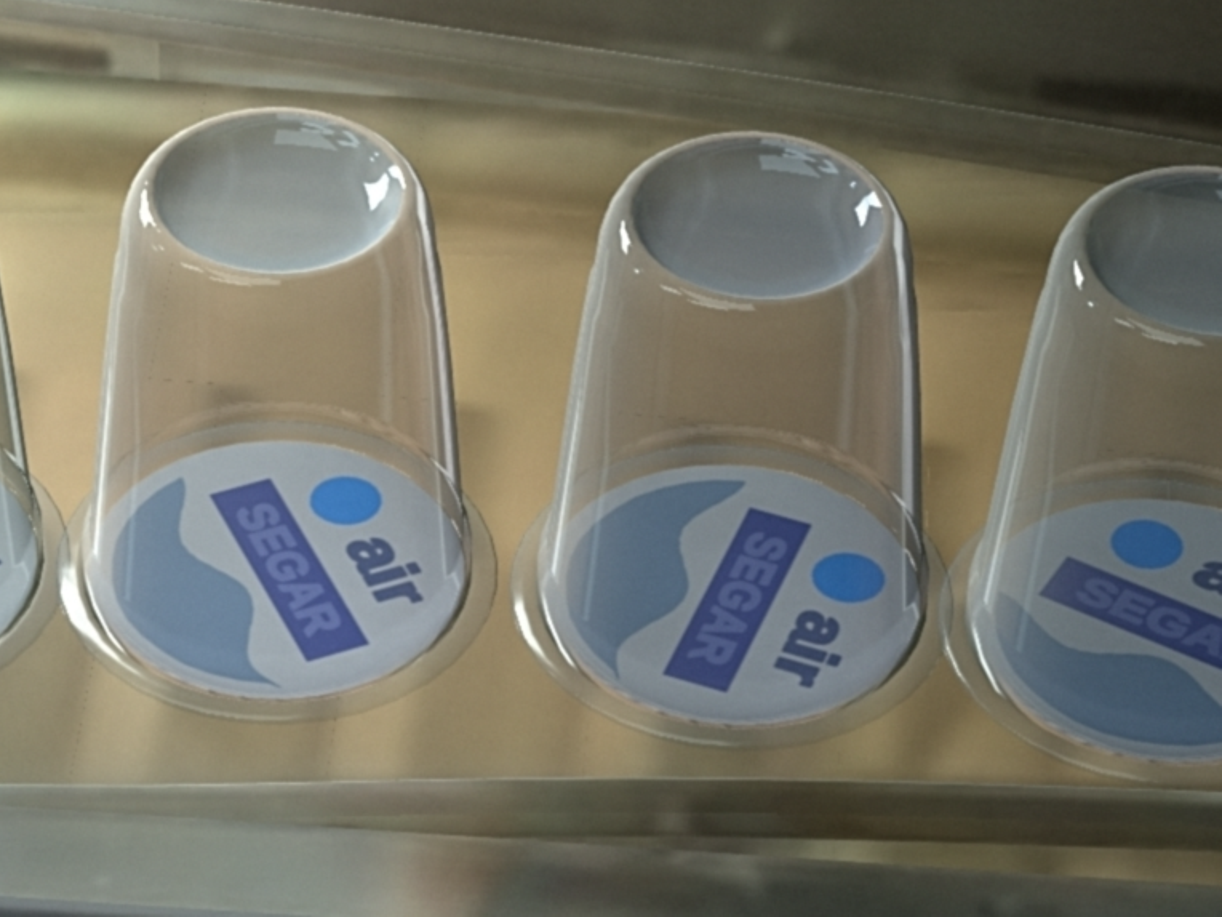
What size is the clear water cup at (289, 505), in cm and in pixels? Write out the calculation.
Physical span ≈ 10.1 cm
Edges: (250, 723), (360, 124)
Span in pixels = √((360 - 250)² + (723 - 124)²) = 609 px
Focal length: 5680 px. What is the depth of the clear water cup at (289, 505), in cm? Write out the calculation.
Distance = focal length × physical span / span in pixels = 5680 × 10.1 / 609 = 94.2 cm
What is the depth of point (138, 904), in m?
0.87
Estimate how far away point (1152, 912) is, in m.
0.88
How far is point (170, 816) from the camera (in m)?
0.89
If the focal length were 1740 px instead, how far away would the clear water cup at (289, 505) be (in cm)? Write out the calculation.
Distance = focal length × physical span / span in pixels = 1740 × 10.1 / 609 = 28.9 cm
